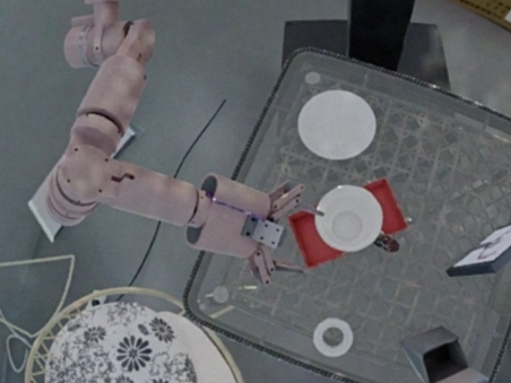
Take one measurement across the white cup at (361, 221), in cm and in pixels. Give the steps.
True size: about 10.2 cm
Edges: (325, 240), (381, 211)
Size in the image = sqrt((381 - 325)^2 + (240 - 211)^2) = 63 px
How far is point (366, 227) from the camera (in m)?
0.62
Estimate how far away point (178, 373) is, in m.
0.81
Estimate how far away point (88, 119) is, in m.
0.34
